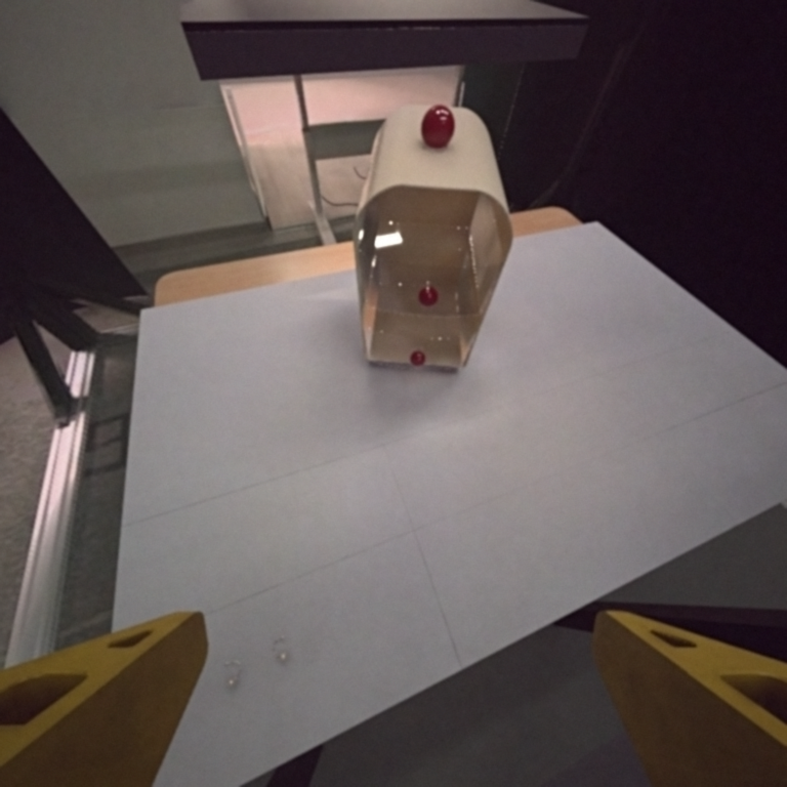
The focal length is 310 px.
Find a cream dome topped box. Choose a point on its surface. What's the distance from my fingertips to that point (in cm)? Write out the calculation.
Where the fingertips would meet: pixel (400, 629), depth ~ 7.4 cm
Cream dome topped box: pixel (418, 189), depth ~ 33.8 cm
Forward = object depth - fingertip depth = 33.8 - 7.4 = 26.4 cm
Right of the fingertips ~ 2.6 cm
Down from the fingertips ~ -28.2 cm
Distance = sqrt(forward**2 + right**2 + down**2) = sqrt(26.4**2 + 2.6**2 + (-28.2)**2) = 38.7 cm
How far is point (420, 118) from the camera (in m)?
0.266
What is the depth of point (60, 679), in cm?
5.2
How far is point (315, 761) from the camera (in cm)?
56.4
